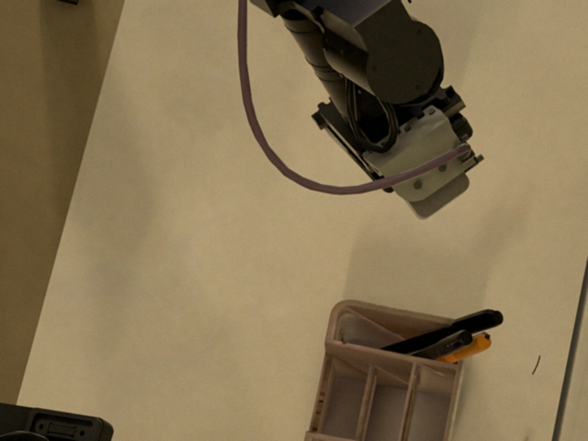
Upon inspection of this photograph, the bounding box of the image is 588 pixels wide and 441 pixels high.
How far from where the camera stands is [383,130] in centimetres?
164.0

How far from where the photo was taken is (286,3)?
5.165 ft

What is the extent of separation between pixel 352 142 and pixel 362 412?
0.214 meters

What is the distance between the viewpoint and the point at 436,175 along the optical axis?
5.217ft

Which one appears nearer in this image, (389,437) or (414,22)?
(414,22)

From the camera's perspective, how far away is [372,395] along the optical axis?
1.791 m

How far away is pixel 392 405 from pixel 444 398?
3.9cm

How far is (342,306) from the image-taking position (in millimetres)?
1735

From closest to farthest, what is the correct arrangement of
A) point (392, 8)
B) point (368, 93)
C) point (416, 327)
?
1. point (392, 8)
2. point (368, 93)
3. point (416, 327)

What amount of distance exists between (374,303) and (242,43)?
10.86 inches

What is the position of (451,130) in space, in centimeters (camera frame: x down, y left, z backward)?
(-6.0, -10.4, -159.3)

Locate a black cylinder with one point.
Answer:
(463, 322)

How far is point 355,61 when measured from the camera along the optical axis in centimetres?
154.0

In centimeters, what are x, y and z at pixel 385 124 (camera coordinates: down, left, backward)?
(-6.6, -6.3, -164.4)

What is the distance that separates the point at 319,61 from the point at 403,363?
0.248 m

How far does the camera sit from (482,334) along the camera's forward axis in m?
1.662

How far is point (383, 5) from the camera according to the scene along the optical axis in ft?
4.992

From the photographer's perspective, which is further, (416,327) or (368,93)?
(416,327)
